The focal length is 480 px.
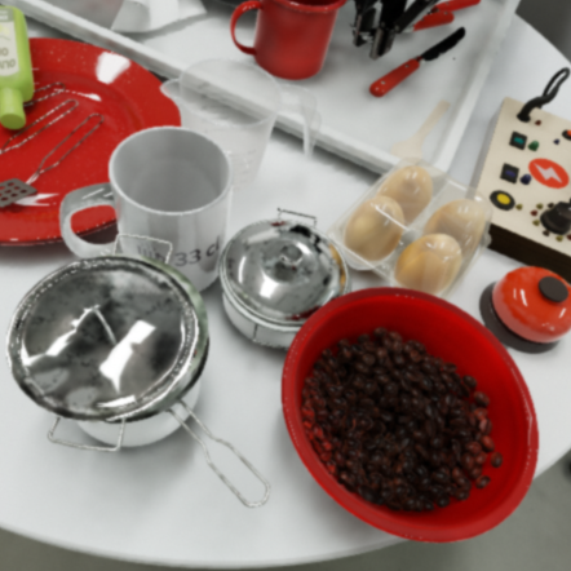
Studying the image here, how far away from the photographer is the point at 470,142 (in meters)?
0.545

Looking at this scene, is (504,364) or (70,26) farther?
(70,26)

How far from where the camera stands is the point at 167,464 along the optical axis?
0.299 meters

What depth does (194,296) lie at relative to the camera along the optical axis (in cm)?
27.3

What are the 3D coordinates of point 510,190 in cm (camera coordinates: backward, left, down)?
(-46.8, -20.6, -8.6)

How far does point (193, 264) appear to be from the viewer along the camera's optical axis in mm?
339

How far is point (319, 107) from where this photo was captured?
1.717 ft

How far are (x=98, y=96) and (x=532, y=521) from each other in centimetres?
117.9

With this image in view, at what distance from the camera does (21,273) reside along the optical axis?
1.166 ft

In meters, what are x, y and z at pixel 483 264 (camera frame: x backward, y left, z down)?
(-0.450, -0.177, -0.017)

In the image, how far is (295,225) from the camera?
0.371m

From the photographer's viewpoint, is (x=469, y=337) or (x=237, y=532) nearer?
(x=237, y=532)

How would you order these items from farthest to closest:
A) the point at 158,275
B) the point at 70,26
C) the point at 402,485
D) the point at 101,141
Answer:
the point at 70,26 > the point at 101,141 > the point at 402,485 > the point at 158,275

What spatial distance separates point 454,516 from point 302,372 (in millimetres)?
121

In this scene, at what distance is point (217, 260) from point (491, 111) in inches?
15.81

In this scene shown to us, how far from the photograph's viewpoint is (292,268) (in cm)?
34.3

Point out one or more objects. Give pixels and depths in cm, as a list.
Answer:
- steel pot [144,429]: 27.1 cm
- clear food pack [407,235]: 35.6 cm
- clear measuring cup [209,94]: 42.3 cm
- green bottle [7,79]: 41.8 cm

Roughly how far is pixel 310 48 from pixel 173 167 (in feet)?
0.784
